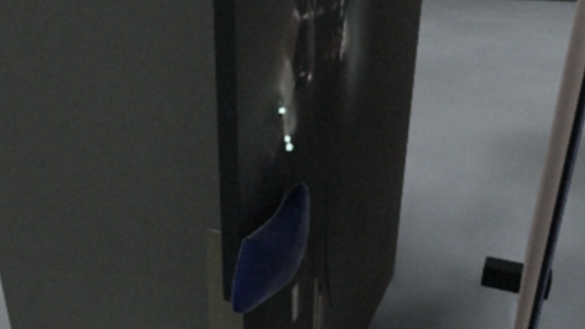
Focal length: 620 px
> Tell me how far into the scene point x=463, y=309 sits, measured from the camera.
29.7 inches.
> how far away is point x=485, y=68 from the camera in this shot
72.9 inches.
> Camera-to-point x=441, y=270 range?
32.9 inches.
